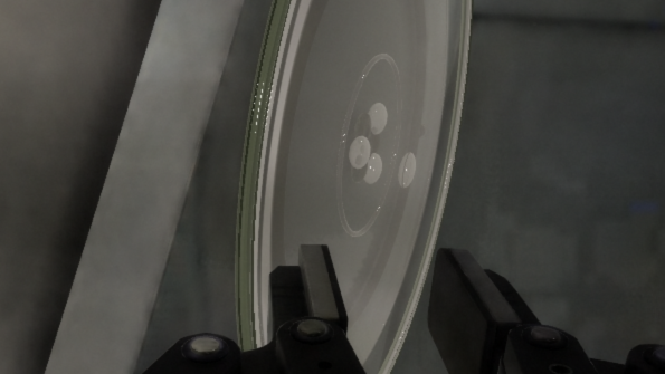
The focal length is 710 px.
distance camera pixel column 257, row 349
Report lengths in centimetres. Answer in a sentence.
Pixel column 257, row 349 sits about 12.5 cm away.

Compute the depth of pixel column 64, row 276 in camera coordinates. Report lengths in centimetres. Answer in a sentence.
The camera is 20.4 cm from pixel column 64, row 276.

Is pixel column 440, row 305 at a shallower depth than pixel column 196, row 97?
yep

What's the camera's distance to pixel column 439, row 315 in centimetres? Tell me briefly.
Looks like 16.5 cm.

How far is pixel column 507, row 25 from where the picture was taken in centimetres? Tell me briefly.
Maybe 47.0 cm.

